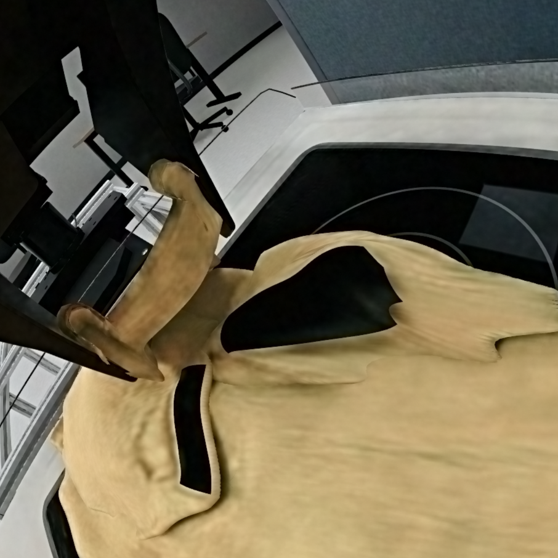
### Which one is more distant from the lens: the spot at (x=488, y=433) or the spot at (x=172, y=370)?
My answer is the spot at (x=172, y=370).

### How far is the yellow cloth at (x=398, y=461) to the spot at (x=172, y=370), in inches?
Just about 4.0 inches.

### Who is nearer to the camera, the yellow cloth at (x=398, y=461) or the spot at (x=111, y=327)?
The yellow cloth at (x=398, y=461) is closest.

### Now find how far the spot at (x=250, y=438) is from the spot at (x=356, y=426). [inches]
Looks like 1.3 inches.

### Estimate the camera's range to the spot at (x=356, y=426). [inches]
3.3 inches.

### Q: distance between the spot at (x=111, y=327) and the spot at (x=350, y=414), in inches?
That's roughly 3.0 inches.

